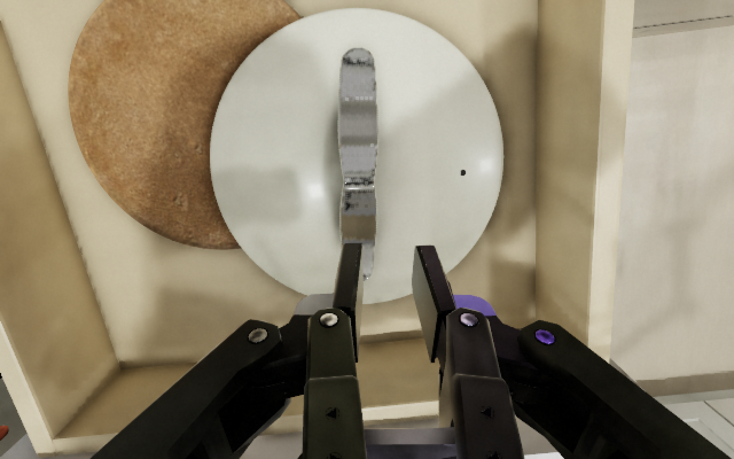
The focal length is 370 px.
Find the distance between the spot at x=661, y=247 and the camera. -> Around 43 inches.
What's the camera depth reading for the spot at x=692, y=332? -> Around 46 inches.
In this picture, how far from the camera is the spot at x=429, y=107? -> Around 10 inches.
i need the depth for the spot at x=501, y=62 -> Around 10 inches.
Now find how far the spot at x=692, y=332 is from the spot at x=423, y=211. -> Around 54 inches.
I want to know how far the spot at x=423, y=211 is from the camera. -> Around 10 inches.
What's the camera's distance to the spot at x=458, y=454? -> Around 3 inches.
